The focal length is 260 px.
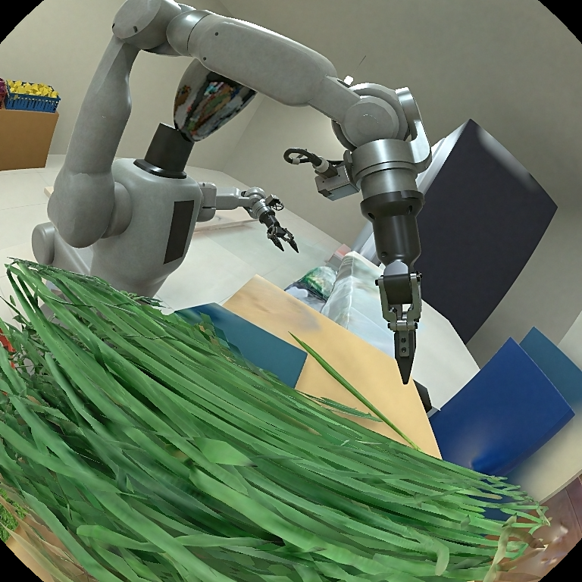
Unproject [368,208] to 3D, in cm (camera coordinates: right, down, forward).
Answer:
(7.8, -8.3, 24.8)

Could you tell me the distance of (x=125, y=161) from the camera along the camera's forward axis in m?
0.45

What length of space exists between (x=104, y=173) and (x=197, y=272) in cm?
158.2

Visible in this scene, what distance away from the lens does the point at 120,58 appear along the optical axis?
210 millimetres

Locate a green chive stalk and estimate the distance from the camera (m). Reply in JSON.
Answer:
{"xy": [328, 367], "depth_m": 0.310}

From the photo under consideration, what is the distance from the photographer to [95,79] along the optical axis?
213 millimetres

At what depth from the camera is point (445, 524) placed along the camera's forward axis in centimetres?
9.9

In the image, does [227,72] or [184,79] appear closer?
[227,72]

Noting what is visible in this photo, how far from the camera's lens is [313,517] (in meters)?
0.09

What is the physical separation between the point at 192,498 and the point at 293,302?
34.8cm

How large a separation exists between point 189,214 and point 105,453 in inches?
22.50

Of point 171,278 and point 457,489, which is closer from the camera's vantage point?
point 457,489

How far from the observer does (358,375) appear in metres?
0.33

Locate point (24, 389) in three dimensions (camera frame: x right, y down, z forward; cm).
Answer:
(-12.8, 4.8, 7.3)

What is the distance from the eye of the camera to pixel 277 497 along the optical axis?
95mm

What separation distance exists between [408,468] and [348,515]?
7.9 cm

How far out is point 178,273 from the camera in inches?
67.32
